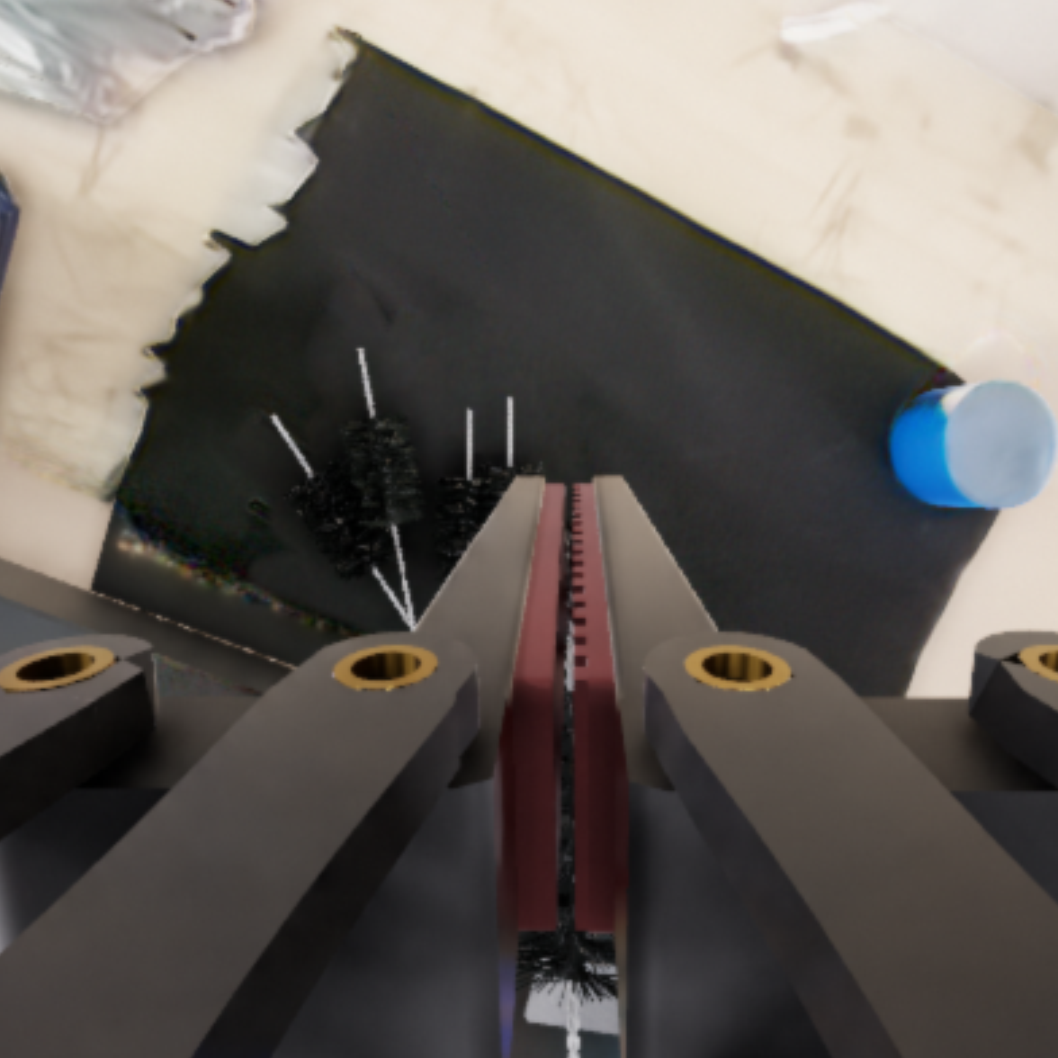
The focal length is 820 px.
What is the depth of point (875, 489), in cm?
34.2
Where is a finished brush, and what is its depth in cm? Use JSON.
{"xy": [457, 541], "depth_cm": 29.8}
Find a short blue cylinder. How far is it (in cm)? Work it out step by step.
Pixel: (935, 435)
Edges: (975, 383), (975, 506)
Apparent size = 506 − 383 = 123 px
Actual size ≈ 4.6 cm
Distance from the camera = focal length × actual size / apparent size = 820 × 4.6 / 123 = 30.7 cm
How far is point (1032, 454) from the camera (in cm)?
31.1
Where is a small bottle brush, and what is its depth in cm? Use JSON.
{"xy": [338, 506], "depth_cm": 30.0}
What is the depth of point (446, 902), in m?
0.045
